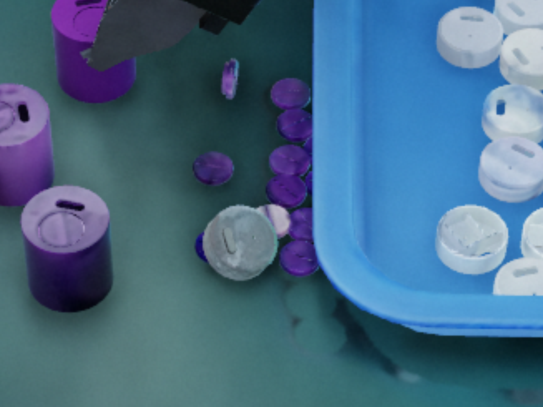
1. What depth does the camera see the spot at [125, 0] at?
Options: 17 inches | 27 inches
27 inches
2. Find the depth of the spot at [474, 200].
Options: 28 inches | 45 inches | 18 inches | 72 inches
28 inches
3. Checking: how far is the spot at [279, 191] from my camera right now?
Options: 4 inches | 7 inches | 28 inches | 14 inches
28 inches
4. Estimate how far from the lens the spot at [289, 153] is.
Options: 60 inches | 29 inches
29 inches
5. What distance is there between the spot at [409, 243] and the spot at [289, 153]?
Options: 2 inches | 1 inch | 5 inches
2 inches
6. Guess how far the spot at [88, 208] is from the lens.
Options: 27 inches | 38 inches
27 inches
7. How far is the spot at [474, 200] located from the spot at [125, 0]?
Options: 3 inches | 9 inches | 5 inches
5 inches
